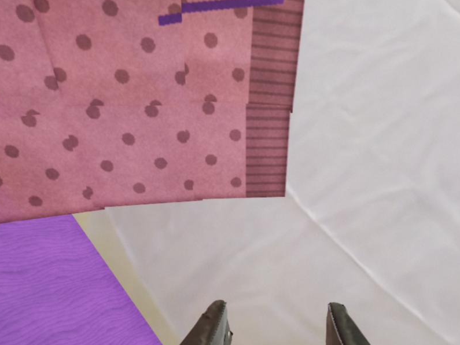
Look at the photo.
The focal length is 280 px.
How far is the surface at (261, 44) in front of your fingers, counting only the gripper's forward direction? [cm] Leave out the unit.

14.2

Across and up/down, how far is the surface at (261, 44) from where the TCP is pointing? [cm]

1.3 to the left and 8.0 up

what's the forward distance to the surface at (440, 203) from the fingertips along the tool axis
[cm] Leave out the unit.

17.9

Relative to my fingertips, how far to the side is the surface at (440, 203)? [cm]

15.9 to the right

